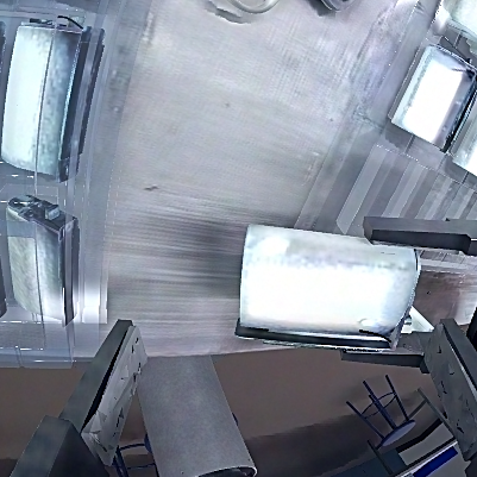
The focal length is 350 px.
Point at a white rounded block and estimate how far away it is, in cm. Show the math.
Position in the image: (331, 274)
Edge pixels: (241, 281), (412, 302)
Size in the image = √((412 − 241)² + (302 − 281)²) = 172 px
Physical size ≈ 6.8 cm
Distance from the camera = focal length × physical size / size in the image = 350 × 6.8 / 172 = 13.8 cm
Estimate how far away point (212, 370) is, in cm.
63.8
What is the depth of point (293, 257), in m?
0.128
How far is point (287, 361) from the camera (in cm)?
180.2
